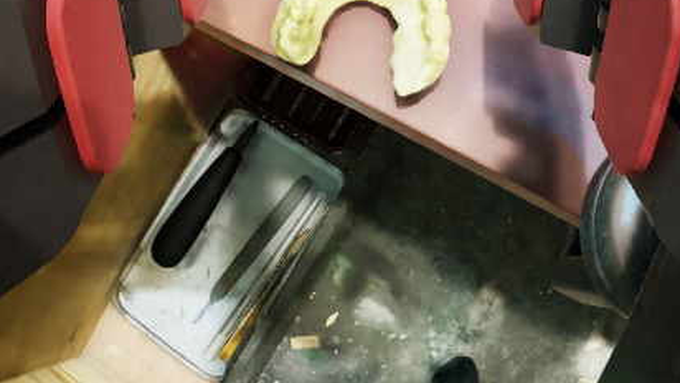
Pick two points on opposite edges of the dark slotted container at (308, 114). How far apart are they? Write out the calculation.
Physical span ≈ 9.8 cm
Edges: (237, 77), (354, 138)
Apparent span = √((354 − 237)² + (138 − 77)²) = 132 px
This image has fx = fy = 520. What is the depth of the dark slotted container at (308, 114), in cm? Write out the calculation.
Distance = focal length × physical span / apparent span = 520 × 9.8 / 132 = 38.6 cm
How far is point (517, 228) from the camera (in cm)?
35.5
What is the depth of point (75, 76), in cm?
6.7
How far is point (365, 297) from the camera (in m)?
0.351
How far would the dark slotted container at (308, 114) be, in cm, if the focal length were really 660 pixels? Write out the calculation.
Distance = focal length × physical span / apparent span = 660 × 9.8 / 132 = 49.0 cm
